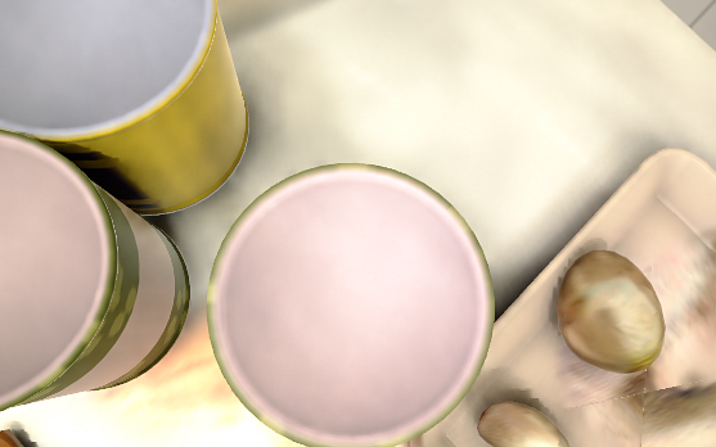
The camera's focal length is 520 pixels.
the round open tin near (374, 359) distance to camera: 0.114 m
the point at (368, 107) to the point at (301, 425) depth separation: 0.124 m
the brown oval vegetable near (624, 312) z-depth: 0.188 m
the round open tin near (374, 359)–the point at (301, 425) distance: 0.021 m
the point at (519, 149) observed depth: 0.235 m
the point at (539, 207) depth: 0.230 m
